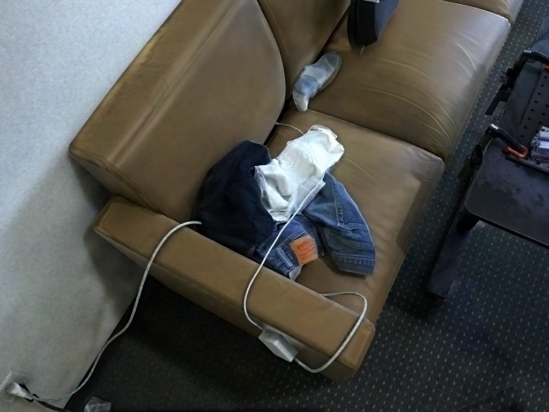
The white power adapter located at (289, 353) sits 105.8 cm from the camera.
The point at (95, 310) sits 144.1 cm from the camera.
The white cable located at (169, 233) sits 107.3 cm from the camera.
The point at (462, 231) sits 168.7 cm from the camera.
